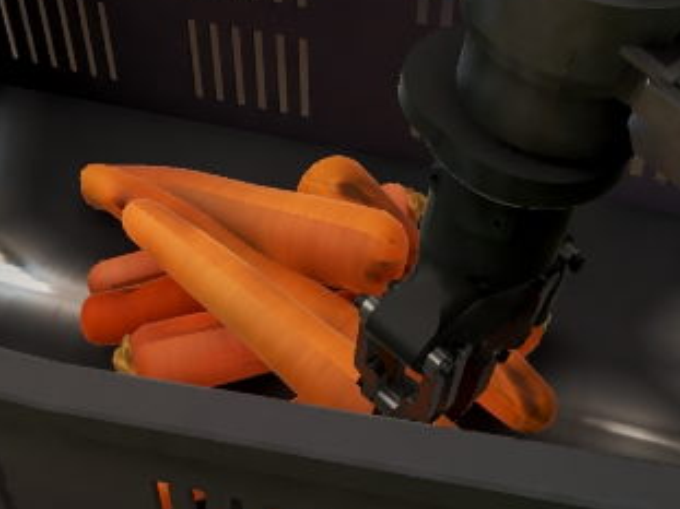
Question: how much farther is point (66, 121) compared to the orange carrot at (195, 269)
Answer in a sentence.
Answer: The depth gap between the orange carrot at (195, 269) and the farther point (66, 121) is 20.8 centimeters.

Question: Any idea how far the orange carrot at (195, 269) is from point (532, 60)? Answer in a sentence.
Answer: The straight-line distance between the orange carrot at (195, 269) and point (532, 60) is 26.6 centimeters.

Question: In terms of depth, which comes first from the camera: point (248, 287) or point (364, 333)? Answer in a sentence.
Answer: The nearer to the camera, of point (248, 287) and point (364, 333), is point (364, 333).

